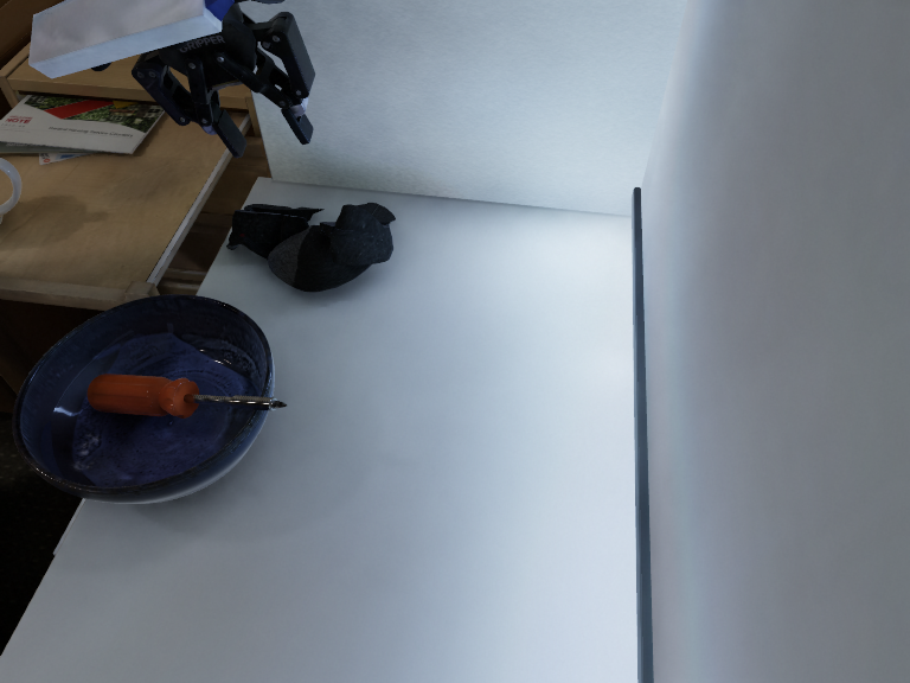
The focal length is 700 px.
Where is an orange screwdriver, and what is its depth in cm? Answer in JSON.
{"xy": [135, 401], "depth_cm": 52.9}
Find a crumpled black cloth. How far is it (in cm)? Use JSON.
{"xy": [281, 243], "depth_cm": 67.4}
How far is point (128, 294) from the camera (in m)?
0.76
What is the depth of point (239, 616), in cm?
47.5
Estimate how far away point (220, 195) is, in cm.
108.5
